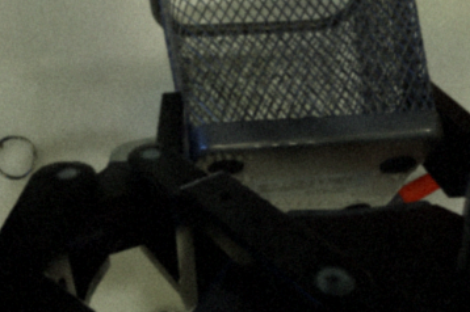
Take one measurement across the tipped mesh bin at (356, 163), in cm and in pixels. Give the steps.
Physical size ~ 7.7 cm
Edges: (164, 37), (416, 4)
Apparent size = sqrt((416 - 164)**2 + (37 - 4)**2) = 254 px
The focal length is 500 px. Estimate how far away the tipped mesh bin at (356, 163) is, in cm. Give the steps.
Distance from the camera = focal length * physical size / apparent size = 500 * 7.7 / 254 = 15.2 cm
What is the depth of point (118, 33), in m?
0.29
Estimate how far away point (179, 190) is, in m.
0.10
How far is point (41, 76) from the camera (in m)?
0.29
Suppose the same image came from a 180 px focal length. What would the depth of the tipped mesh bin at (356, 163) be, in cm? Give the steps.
Distance from the camera = focal length * physical size / apparent size = 180 * 7.7 / 254 = 5.5 cm
